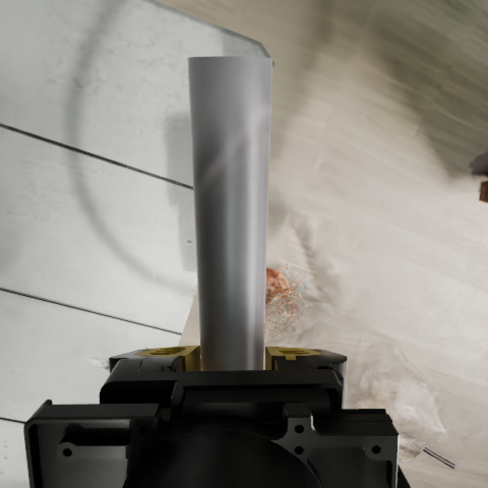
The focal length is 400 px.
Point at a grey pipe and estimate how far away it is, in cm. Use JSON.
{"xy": [220, 102], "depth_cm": 13.2}
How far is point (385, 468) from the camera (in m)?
0.109
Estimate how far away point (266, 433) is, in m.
0.104
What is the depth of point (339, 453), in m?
0.108
